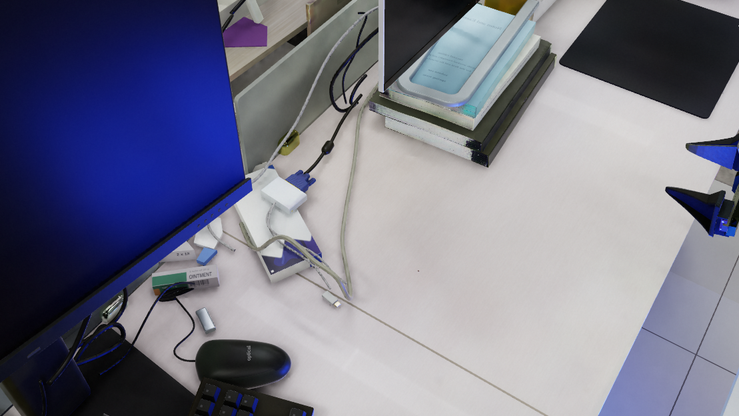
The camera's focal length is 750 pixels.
- the black cable located at (88, 359) depth from viewpoint: 0.874 metres
- lens-to-black book located at (478, 141) distance: 1.139 metres
- the black computer mouse located at (222, 359) camera range: 0.900 metres
